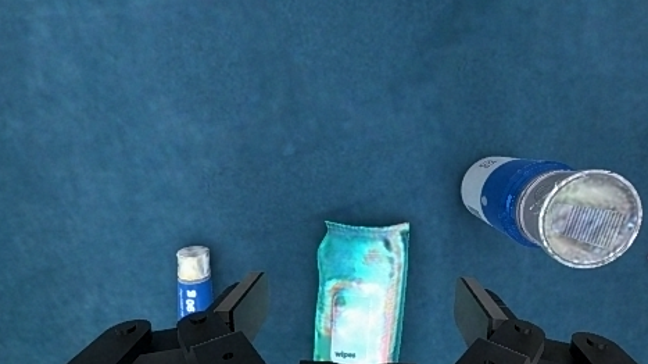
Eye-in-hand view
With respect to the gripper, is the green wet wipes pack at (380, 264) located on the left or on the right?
right
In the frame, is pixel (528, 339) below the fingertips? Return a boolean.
True
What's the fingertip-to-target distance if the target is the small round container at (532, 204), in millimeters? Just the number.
127
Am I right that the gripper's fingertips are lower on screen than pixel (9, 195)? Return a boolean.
True
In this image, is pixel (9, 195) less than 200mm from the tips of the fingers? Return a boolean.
False
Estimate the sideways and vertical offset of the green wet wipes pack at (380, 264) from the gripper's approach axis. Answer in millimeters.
17 to the right, 49 down
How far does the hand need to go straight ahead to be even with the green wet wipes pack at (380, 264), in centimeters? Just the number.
15.5
